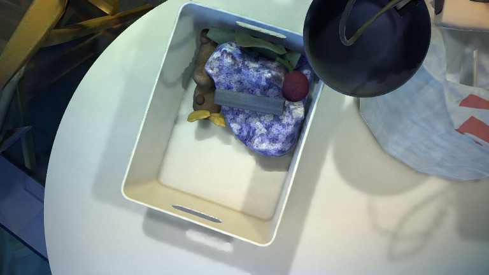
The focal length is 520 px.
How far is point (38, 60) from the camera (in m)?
1.965
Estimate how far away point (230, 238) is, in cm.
108.3
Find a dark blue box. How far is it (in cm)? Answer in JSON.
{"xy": [275, 104], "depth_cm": 95.7}
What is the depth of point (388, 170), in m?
1.039
